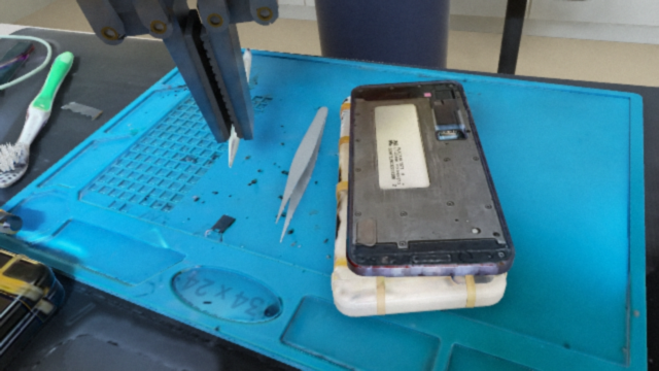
Input: How long would a straight line from the black banded phone at pixel column 13, row 339 to the open phone at pixel column 412, row 228 be in centimeters? Format: JSON
Output: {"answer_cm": 18.1}
Input: The spot at pixel column 575, row 250 further away than the metal blade at pixel column 81, row 108? Format: JSON
Output: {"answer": false}
Input: What's the z-distance of the black banded phone at pixel column 13, row 339 from the camera in centimeters? Format: JSON
Output: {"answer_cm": 20.5}
Input: Is the distance from the camera to the open phone at pixel column 412, row 228 smaller than the distance from the camera to the silver metal tweezers at pixel column 311, row 144? Format: JSON
Output: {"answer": true}
Input: Tell which is farther away: the spot at pixel column 43, row 56 or the white banded phone at pixel column 391, row 300. Format: JSON
Output: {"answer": "spot at pixel column 43, row 56"}
Input: Range to the white stick at pixel column 233, row 139 in centimeters? Format: JSON
Output: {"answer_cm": 23.7}
Input: Compare the depth of the spot at pixel column 71, row 173 and the spot at pixel column 496, row 49. Which is farther? Format: JSON
Output: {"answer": "spot at pixel column 496, row 49"}
